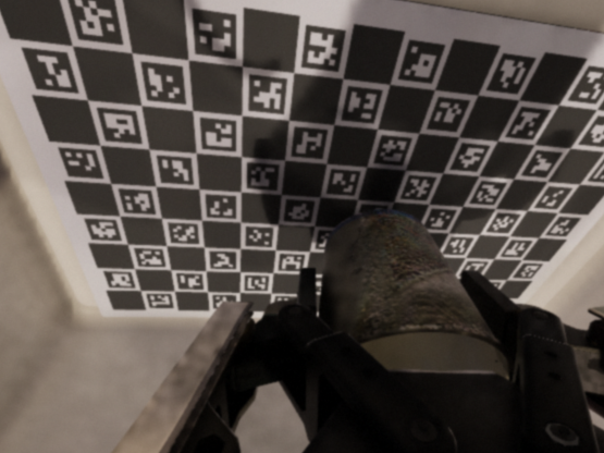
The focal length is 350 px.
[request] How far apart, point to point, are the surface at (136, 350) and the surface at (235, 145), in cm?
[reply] Going straight from the surface at (136, 350) to the surface at (235, 145) covers 15.1 cm.
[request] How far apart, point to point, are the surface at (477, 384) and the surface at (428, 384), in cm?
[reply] Going straight from the surface at (477, 384) to the surface at (428, 384) covers 1.2 cm.
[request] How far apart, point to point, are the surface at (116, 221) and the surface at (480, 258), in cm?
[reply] Going straight from the surface at (116, 221) to the surface at (480, 258) covers 21.3 cm.
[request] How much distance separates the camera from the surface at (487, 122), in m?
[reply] Looking through the camera, the surface at (487, 122) is about 0.156 m away.
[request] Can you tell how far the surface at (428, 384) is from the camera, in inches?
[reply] The distance from the camera to the surface at (428, 384) is 3.4 in.
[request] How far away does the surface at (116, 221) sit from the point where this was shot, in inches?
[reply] Looking through the camera, the surface at (116, 221) is about 7.2 in away.
